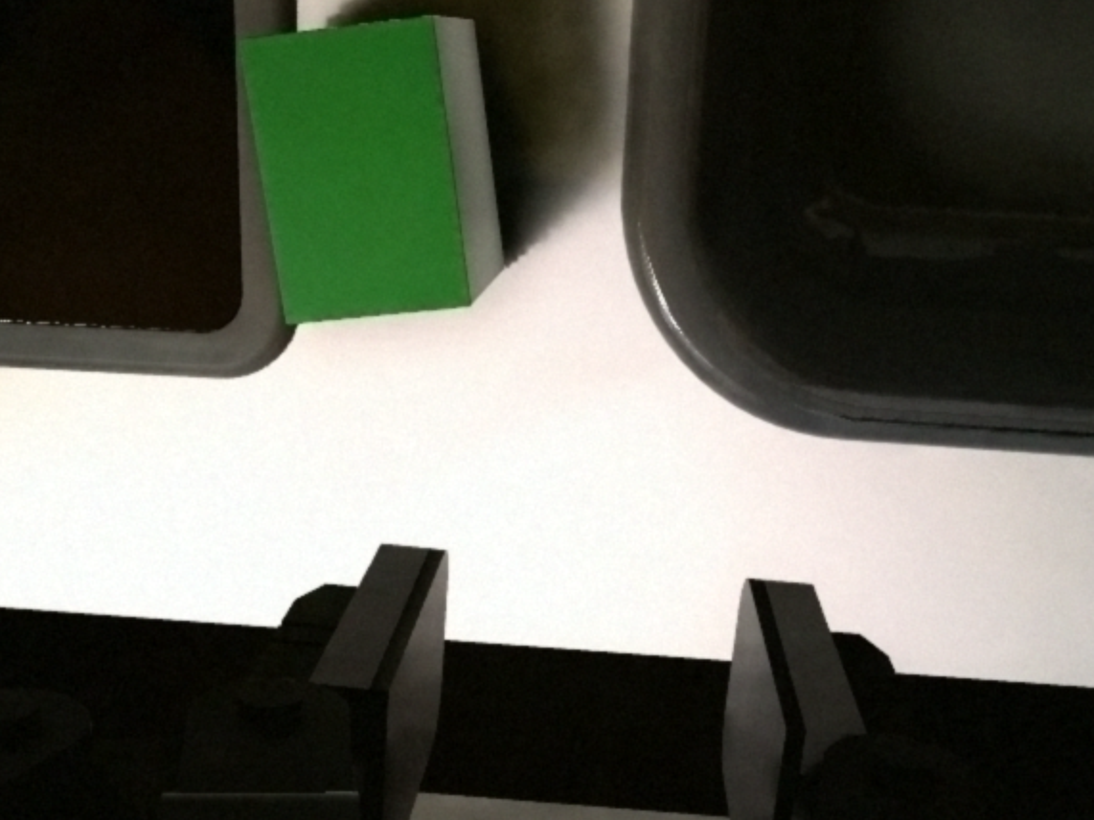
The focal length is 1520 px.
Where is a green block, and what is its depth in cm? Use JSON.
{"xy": [393, 100], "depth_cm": 20.1}
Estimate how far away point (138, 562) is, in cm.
26.3
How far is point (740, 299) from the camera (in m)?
0.244
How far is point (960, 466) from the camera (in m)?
0.246
